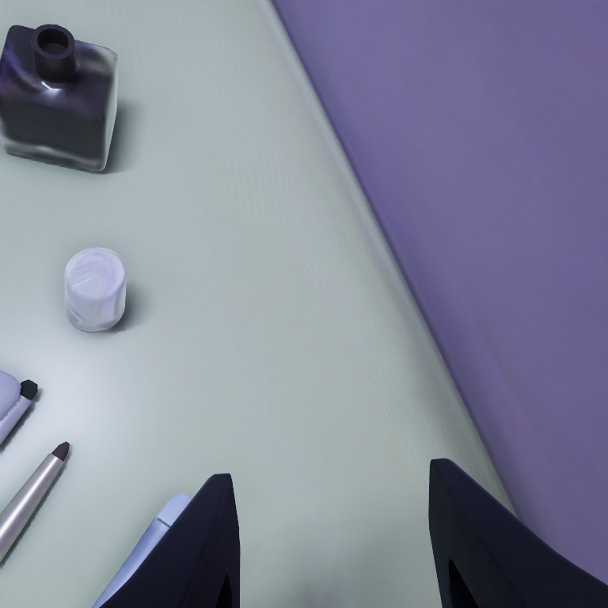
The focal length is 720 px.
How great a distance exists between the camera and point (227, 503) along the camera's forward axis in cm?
10.3

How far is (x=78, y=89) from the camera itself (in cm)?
20.5

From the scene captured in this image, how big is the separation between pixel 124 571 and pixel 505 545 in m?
0.143

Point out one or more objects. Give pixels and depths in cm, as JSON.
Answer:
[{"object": "thin brush", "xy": [29, 390], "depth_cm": 20.2}, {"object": "dark nail polish bottle", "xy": [64, 72], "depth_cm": 20.0}]

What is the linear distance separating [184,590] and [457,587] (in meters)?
0.043

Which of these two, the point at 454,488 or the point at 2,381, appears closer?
the point at 454,488

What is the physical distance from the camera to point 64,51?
0.638 feet

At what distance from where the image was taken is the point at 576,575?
7.2cm

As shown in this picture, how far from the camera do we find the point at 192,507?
0.096 meters

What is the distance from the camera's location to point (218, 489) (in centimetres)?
10.2

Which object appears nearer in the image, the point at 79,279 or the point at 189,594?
the point at 189,594

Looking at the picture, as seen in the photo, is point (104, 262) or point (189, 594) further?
point (104, 262)

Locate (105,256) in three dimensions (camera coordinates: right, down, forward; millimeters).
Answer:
(-54, -13, 196)

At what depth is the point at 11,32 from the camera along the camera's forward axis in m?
0.206

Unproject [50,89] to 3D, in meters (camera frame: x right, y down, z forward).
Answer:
(-0.071, -0.060, 0.203)

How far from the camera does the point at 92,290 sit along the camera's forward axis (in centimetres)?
19.3
